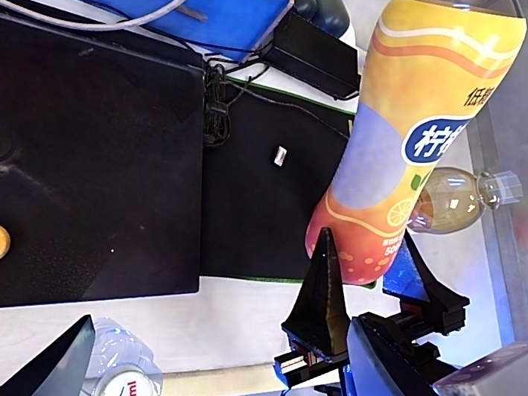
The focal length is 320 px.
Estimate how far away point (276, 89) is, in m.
0.45
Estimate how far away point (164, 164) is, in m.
0.32
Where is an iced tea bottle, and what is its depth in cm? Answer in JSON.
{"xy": [454, 10], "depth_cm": 14.0}
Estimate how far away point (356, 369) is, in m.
0.09
